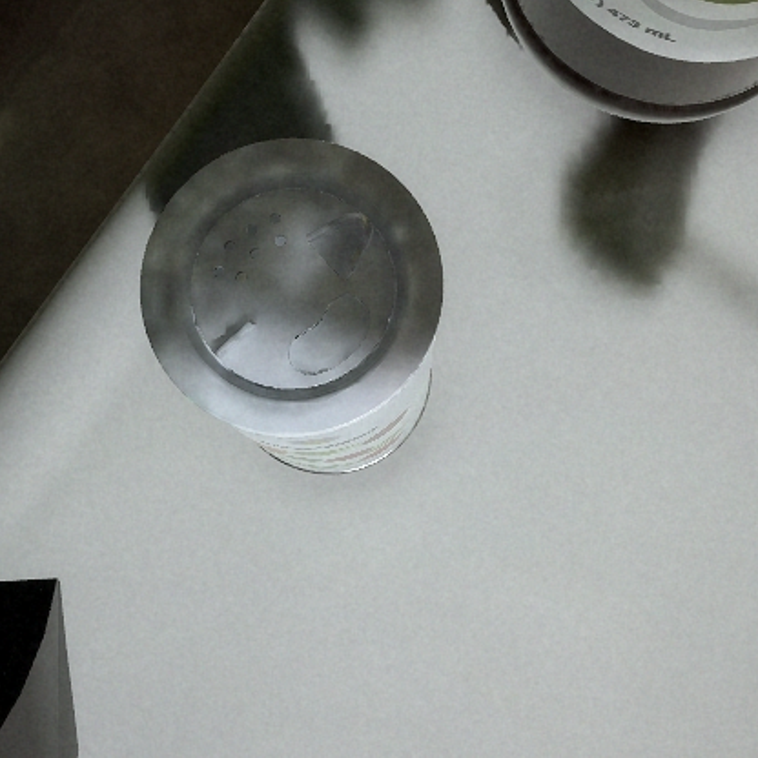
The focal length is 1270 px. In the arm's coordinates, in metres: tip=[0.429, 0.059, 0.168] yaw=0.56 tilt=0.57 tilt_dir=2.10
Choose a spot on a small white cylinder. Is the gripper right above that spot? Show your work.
Small white cylinder: pixel (327, 327)
Going straight down, the gripper lands at: (386, 564)
Offset right in the picture ≈ -0.010 m
Offset up in the picture ≈ 0.035 m
Picture right, in the arm's axes = (cos(yaw), sin(yaw)) = (cos(0.56), sin(0.56)) = (0.847, 0.531)
Picture up, in the arm's axes = (-sin(yaw), cos(yaw)) = (-0.531, 0.847)
Move = offset right × picture right + offset up × picture up = -0.010 × (0.847, 0.531) + 0.035 × (-0.531, 0.847) = (-0.027, 0.024) m
New position = tip + move = (0.429, 0.059) + (-0.027, 0.024) = (0.402, 0.083) m
Distance to move = √((-0.027)² + 0.024²) = 0.036 m
Lined up (within 0.02 m)? 0.036 ≥ 0.02, so no
